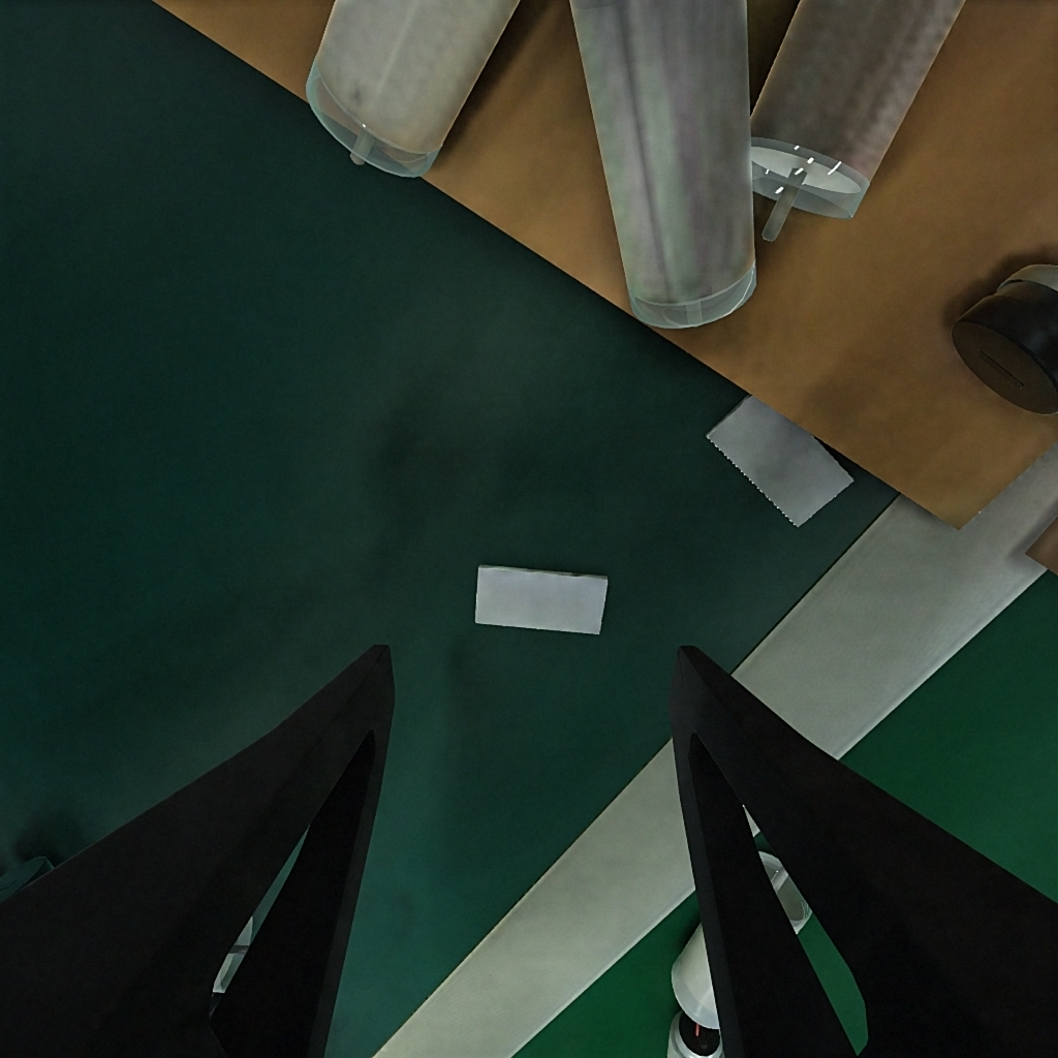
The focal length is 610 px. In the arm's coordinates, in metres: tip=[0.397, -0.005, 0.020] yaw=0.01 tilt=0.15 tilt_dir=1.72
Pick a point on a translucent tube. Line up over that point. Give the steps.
Translucent tube: at (671, 144)
Spot straight below the gripper: (534, 589)
Gap right in the picture ≈ 0.014 m
Gap up in the picture ≈ 0.083 m
Picture right, in the arm's axes = (cos(yaw), sin(yaw)) = (cos(0.01), sin(0.01)) = (1.000, 0.010)
Picture up, in the arm's axes = (-sin(yaw), cos(yaw)) = (-0.010, 1.000)
Move = gap right × picture right + gap up × picture up = 0.014 × (1.000, 0.010) + 0.083 × (-0.010, 1.000) = (0.013, 0.083) m
New position = tip + move = (0.397, -0.005) + (0.013, 0.083) = (0.410, 0.078) m
Length of the move = √(0.013² + 0.083²) = 0.084 m
Lined up before the move (within 0.02 m)? 0.084 ≥ 0.02, so no
